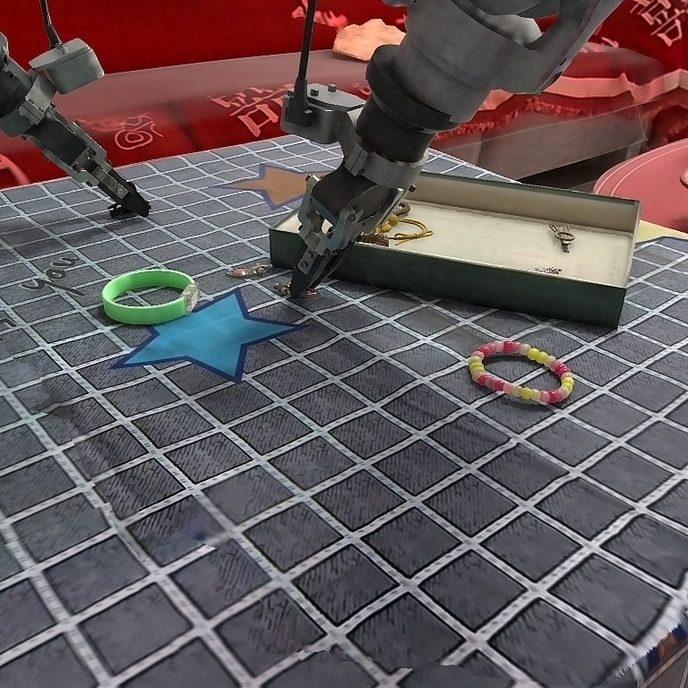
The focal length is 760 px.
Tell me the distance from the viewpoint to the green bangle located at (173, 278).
approximately 605 mm

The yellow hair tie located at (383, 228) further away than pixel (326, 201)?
yes

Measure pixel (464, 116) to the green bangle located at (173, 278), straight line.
approximately 272 mm

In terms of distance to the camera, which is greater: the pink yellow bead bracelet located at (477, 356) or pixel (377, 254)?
pixel (377, 254)

